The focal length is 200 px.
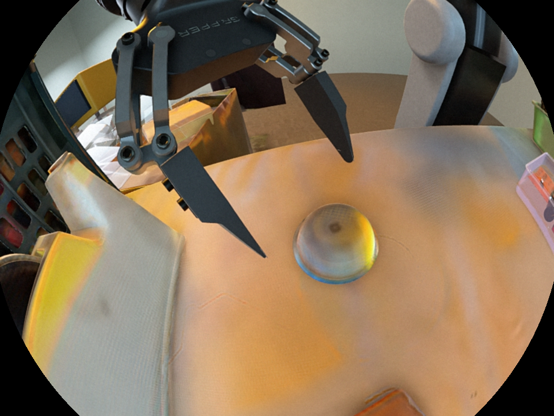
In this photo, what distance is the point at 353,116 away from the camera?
157.6 cm

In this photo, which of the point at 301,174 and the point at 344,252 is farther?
the point at 301,174

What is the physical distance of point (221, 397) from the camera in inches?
2.85

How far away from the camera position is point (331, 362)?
3.10 inches

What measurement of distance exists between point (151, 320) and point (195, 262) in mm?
54

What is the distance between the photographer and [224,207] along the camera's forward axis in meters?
0.072

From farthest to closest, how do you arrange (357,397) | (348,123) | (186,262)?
1. (348,123)
2. (186,262)
3. (357,397)

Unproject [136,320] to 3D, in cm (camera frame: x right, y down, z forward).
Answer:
(-8.1, 6.5, 8.1)

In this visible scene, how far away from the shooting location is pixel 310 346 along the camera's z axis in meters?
0.087

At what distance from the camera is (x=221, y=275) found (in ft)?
0.406

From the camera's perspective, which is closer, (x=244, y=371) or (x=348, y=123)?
(x=244, y=371)

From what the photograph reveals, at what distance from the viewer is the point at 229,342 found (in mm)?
95

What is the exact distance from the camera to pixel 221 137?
18.20 inches

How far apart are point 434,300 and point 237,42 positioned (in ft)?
0.571

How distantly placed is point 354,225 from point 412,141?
0.493 feet

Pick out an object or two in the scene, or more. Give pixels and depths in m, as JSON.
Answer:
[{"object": "steel bowl", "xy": [324, 244], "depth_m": 0.103}]

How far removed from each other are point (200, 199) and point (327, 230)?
0.070 m

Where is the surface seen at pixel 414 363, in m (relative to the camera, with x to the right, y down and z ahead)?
(0.075, 0.085, 0.065)
